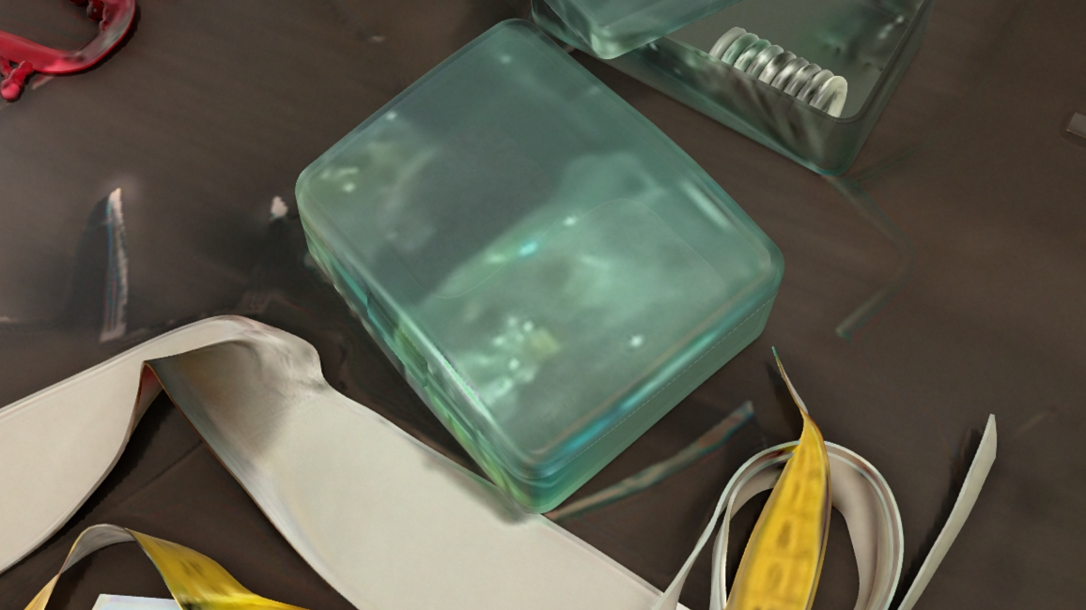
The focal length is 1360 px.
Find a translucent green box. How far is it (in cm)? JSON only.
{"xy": [595, 301], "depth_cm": 34.8}
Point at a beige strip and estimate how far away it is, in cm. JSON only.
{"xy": [470, 547], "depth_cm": 35.3}
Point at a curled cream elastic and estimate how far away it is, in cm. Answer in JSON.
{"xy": [854, 500], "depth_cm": 34.6}
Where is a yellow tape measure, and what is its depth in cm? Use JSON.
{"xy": [780, 555], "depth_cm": 32.5}
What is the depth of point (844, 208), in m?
0.40
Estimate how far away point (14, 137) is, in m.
0.43
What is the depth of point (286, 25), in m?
0.45
